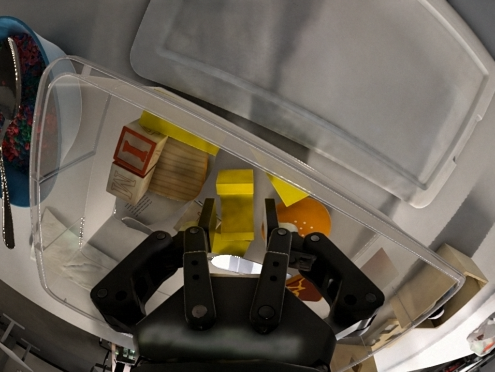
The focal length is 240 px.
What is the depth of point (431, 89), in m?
0.168
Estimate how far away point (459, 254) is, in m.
0.271
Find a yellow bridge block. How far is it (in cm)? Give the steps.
Pixel: (233, 211)
Edge pixels: (234, 169), (235, 240)
Span in pixels = √((235 - 234)² + (240 - 169)²) = 71 px
Actual span ≈ 6.4 cm
Distance = focal length · actual span / span in pixels = 240 · 6.4 / 71 = 21.6 cm
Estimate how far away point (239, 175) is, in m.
0.202
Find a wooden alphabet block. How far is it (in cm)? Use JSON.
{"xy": [135, 142], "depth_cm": 16.4}
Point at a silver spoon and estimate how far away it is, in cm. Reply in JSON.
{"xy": [15, 80], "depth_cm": 12.5}
